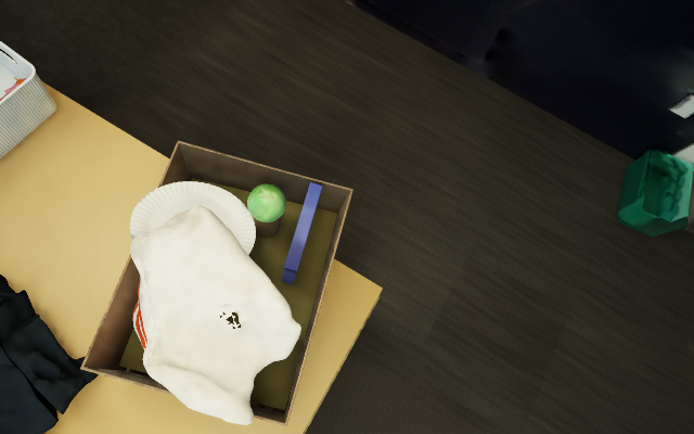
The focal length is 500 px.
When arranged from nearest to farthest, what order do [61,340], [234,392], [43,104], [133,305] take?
1. [234,392]
2. [133,305]
3. [61,340]
4. [43,104]

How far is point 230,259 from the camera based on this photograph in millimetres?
842

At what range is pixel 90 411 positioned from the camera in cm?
107.3

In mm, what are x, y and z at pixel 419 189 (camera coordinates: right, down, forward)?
(318, -122, 2184)

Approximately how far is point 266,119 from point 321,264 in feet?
3.946

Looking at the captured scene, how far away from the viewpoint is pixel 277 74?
7.387 feet

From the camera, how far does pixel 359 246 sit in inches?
81.02

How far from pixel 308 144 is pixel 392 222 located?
0.499m

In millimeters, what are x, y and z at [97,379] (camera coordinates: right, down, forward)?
(-552, 358, 1095)

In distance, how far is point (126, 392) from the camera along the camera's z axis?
3.595 ft

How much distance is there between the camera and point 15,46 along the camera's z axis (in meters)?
2.094

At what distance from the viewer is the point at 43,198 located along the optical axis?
1.198m

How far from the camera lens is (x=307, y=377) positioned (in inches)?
45.90

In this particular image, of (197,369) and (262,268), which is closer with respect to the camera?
(197,369)

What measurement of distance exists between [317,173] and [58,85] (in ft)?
3.740

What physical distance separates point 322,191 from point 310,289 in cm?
22.2

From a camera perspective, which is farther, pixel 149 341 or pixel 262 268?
pixel 262 268
